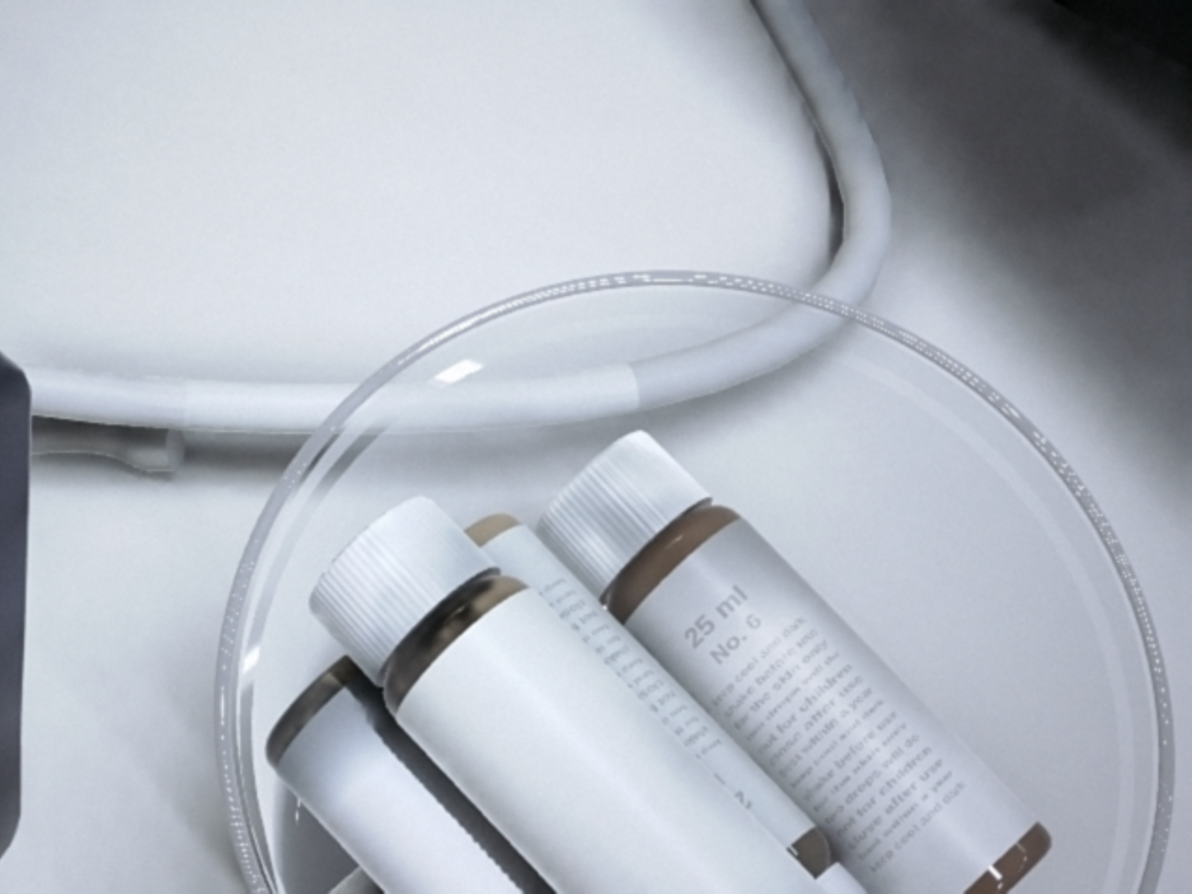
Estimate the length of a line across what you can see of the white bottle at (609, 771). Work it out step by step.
Physical size ≈ 2.4 cm
Edges: (523, 856), (662, 721)
Apparent size = sqrt((662 - 523)^2 + (856 - 721)^2) = 194 px
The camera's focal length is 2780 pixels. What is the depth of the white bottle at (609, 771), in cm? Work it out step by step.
Distance from the camera = focal length * physical size / apparent size = 2780 * 2.4 / 194 = 34.4 cm
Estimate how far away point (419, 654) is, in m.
0.339
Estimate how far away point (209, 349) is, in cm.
42.4
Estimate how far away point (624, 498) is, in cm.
36.8
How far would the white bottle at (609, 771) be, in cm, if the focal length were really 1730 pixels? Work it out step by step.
Distance from the camera = focal length * physical size / apparent size = 1730 * 2.4 / 194 = 21.4 cm
